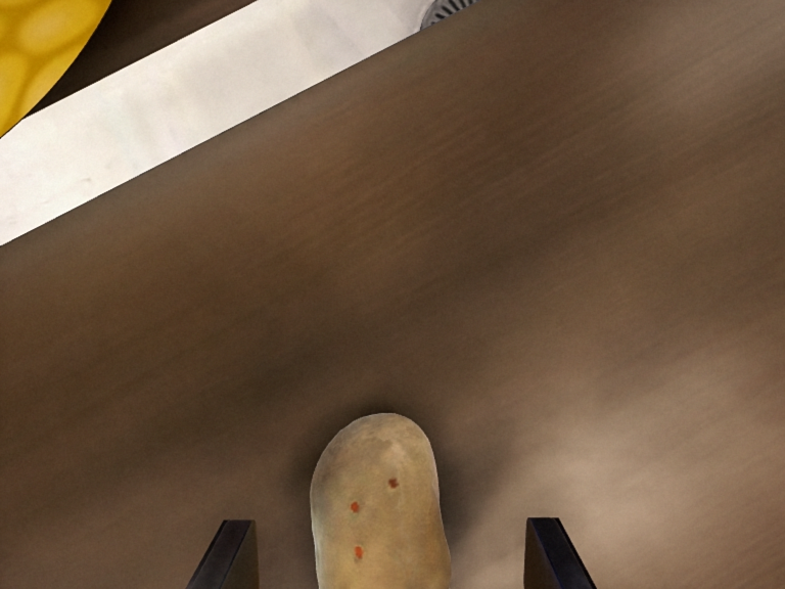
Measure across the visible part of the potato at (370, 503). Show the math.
Real size ~ 3.4 cm
Edge pixels: (310, 508), (439, 499)
Size in the image = sqrt((439 - 310)**2 + (508 - 499)**2) = 129 px
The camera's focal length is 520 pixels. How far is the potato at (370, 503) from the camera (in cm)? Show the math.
Depth = focal length * real size / size in the image = 520 * 3.4 / 129 = 13.7 cm
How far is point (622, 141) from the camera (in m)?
0.17
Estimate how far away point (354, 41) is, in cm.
93.7
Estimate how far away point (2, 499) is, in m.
0.17
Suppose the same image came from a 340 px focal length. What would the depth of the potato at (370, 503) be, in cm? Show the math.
Depth = focal length * real size / size in the image = 340 * 3.4 / 129 = 9.0 cm
